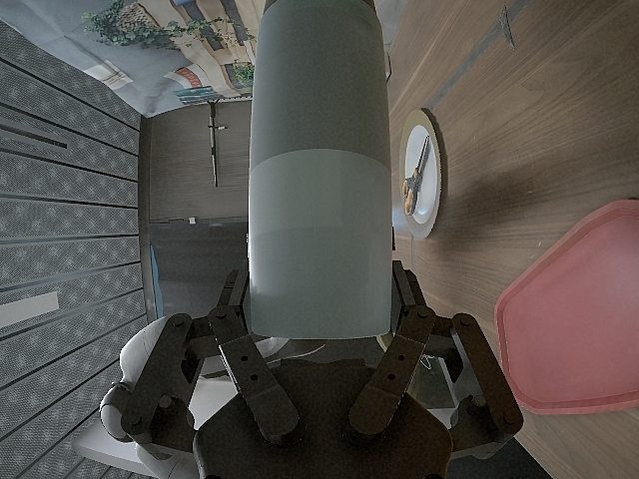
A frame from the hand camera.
real distance the scissors @ 411,184 to the tall container @ 337,241 (inches): 21.3
the spot at pixel 19,425 depth (from camera) (inches): 29.3
estimated depth of the tall container @ 337,241 (inches): 5.0
camera depth of the spot at pixel 219,375 (inches): 19.0
sensor-to-scissors @ 411,184 distance (inches): 24.5
the spot at pixel 592,385 depth estimate (inches): 6.5
farther target (the spot at pixel 382,110, the spot at pixel 564,421): spot at pixel 564,421
